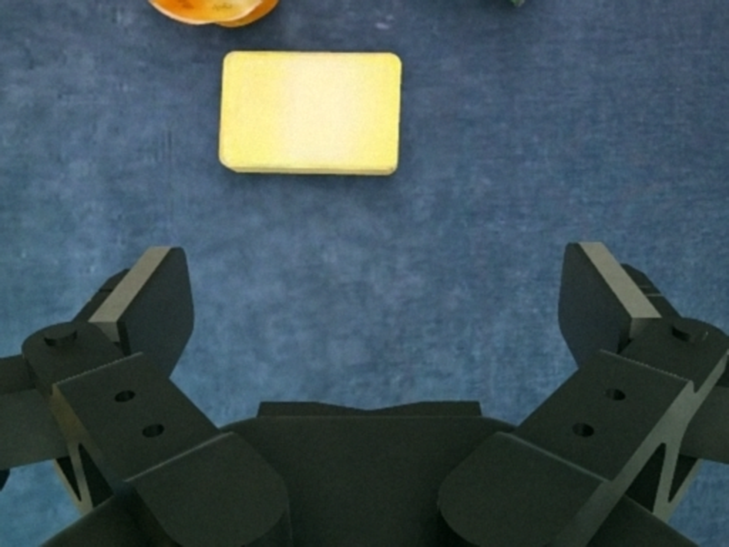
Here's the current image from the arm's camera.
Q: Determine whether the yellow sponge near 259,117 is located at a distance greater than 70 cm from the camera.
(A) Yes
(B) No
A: (B) No
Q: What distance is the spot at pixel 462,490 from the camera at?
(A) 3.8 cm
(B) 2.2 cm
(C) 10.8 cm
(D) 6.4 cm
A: (D) 6.4 cm
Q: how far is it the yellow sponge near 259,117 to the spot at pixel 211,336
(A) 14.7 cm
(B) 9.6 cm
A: (A) 14.7 cm
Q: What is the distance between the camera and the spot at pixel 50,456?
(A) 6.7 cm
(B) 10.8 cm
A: (B) 10.8 cm
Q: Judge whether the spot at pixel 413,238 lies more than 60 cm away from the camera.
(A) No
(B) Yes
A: (A) No
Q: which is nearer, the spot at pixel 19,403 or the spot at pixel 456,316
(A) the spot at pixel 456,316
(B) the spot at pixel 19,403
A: (B) the spot at pixel 19,403
